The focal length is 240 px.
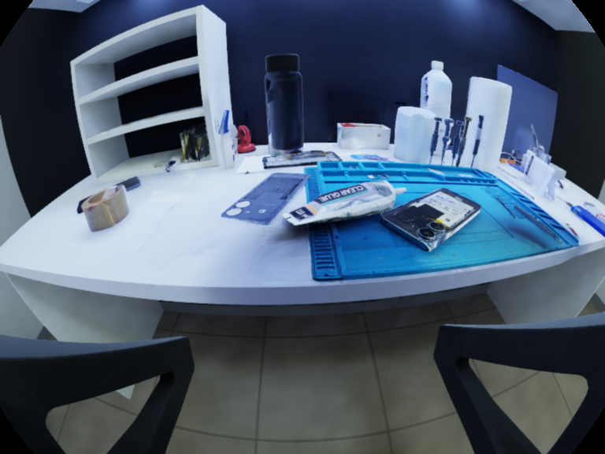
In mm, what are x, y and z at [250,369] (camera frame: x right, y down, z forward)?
(-203, 550, 813)

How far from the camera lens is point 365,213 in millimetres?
284

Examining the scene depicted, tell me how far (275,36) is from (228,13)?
14.8 centimetres

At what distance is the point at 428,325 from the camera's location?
0.936 meters

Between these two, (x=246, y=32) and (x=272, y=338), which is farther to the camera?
(x=272, y=338)

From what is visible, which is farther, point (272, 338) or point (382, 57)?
point (272, 338)

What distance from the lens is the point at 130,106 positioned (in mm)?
550

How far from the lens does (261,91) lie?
568mm

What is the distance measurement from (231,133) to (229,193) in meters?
0.245

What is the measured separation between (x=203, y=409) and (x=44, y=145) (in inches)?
48.76

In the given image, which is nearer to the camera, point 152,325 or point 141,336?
point 141,336

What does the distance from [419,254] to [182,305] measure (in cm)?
109.4

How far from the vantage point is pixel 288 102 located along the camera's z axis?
467 mm

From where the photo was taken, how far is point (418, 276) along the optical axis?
0.207m

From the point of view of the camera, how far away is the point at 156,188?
419 mm

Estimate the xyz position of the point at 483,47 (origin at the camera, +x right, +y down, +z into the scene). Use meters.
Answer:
(0.565, -0.560, 0.457)

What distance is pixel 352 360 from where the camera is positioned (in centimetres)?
83.6
